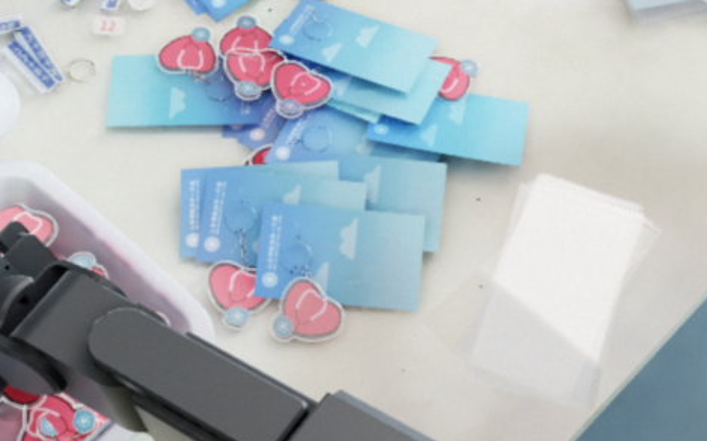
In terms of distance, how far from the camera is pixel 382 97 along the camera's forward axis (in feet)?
4.09

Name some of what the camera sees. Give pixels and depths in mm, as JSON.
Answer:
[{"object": "blue card", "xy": [421, 187], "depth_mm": 1204}]

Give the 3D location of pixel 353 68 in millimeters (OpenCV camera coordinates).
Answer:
(0, -133, 1259)

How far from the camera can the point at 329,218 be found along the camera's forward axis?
3.887 feet

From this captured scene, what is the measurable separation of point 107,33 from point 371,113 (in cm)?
25.7

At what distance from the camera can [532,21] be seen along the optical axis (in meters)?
1.32

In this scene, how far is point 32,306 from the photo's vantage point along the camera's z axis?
37.26 inches

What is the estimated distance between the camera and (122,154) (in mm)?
1243

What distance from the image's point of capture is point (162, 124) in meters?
1.25

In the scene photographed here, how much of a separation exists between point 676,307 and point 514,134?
0.20 meters

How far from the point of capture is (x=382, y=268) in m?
1.17

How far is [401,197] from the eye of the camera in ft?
3.94

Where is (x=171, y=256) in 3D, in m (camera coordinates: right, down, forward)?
(-0.150, 0.030, 1.191)
